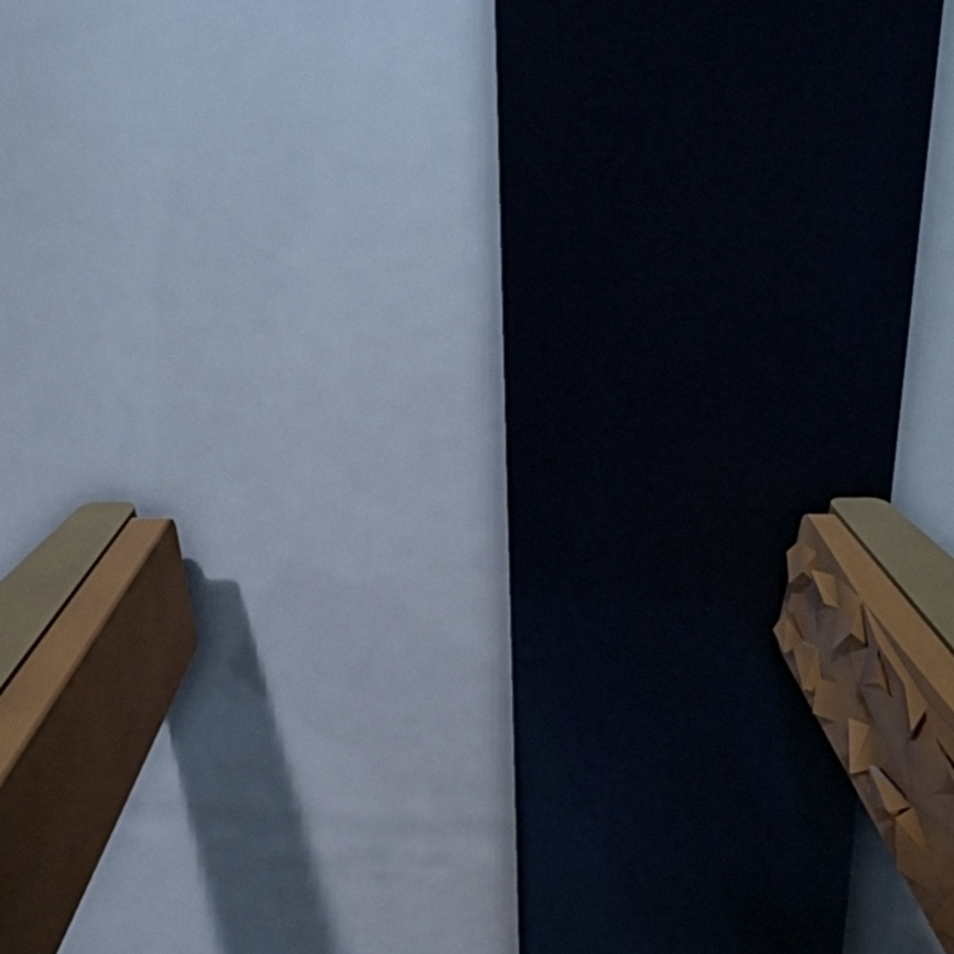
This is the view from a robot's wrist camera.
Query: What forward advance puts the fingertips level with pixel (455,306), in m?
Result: 0.012 m
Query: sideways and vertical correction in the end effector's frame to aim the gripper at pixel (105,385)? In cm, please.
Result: left by 3.1 cm and up by 1.2 cm
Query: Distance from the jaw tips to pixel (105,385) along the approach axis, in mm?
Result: 11 mm
